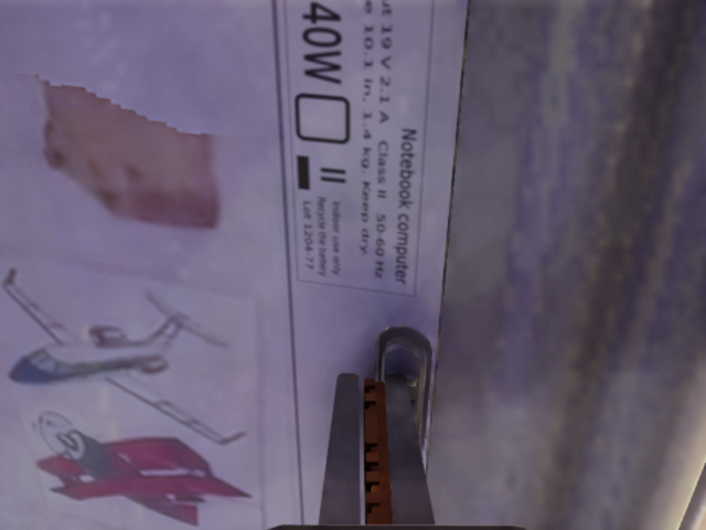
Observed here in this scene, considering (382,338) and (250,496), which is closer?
(382,338)

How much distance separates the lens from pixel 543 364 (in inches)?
4.66

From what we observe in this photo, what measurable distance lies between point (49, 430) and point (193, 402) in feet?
0.150

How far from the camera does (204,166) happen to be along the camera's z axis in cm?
11.9

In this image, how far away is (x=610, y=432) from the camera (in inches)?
4.82

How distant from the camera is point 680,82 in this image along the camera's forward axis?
91 millimetres

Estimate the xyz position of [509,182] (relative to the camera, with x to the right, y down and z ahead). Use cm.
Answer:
(2.4, -1.2, 10.7)

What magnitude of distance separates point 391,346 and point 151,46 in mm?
65

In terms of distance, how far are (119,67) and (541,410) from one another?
0.298 feet

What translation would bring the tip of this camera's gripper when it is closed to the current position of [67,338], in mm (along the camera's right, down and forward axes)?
(-65, -11, 16)

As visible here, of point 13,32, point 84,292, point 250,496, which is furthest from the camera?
point 250,496

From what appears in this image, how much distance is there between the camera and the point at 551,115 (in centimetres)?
9.8

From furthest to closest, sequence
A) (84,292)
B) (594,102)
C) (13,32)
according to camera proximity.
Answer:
(84,292) → (13,32) → (594,102)

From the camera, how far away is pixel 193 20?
10.5 cm

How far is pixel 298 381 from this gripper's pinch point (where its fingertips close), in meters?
0.016

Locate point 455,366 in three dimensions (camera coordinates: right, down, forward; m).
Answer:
(0.019, 0.018, 0.129)

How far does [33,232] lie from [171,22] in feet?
0.182

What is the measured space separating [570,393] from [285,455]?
0.065m

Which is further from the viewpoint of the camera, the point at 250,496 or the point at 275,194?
the point at 250,496

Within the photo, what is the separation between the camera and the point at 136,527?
18.5 centimetres

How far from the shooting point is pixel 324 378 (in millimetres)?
139

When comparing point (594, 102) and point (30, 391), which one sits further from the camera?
point (30, 391)

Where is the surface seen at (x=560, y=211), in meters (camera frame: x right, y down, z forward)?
(0.030, -0.008, 0.103)

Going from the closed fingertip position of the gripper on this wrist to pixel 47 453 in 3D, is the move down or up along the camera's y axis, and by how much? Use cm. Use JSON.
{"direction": "down", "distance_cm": 2.0}

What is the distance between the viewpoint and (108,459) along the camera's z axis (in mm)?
172

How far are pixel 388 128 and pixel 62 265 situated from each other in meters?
0.074

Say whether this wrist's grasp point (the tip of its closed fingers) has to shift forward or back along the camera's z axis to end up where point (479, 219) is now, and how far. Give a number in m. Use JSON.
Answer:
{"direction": "back", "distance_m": 0.024}
